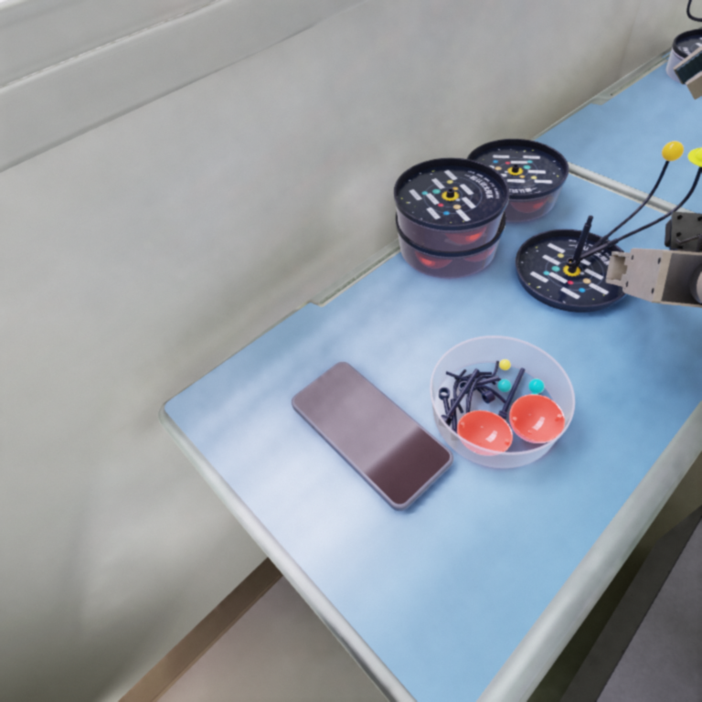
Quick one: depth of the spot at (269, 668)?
About 40 inches.
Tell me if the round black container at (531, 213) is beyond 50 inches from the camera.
No.
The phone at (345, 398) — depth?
About 20 inches.
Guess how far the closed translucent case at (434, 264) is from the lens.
About 23 inches.
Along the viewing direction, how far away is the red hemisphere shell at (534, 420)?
About 19 inches.
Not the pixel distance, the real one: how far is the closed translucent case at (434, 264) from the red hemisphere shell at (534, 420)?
About 8 inches.
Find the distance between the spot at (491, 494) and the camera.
About 17 inches.
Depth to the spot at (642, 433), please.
About 18 inches.
